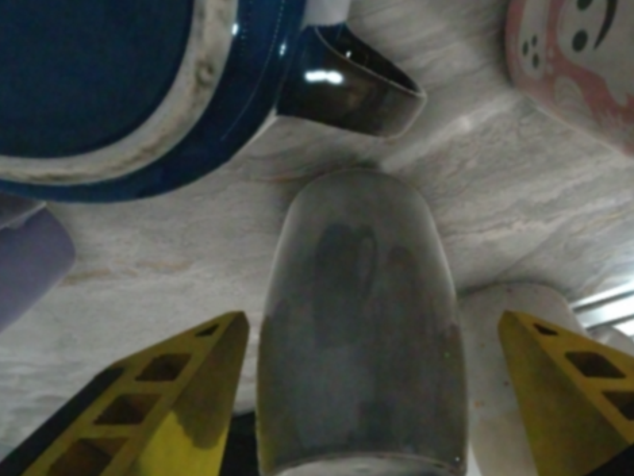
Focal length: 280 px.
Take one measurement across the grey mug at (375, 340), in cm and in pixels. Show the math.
Real size: about 6.3 cm
Edge pixels: (258, 340), (463, 340)
Size in pixels = 463 - 258 = 205 px
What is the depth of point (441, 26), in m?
0.106
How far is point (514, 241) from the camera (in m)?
0.163
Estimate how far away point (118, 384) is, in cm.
7.1
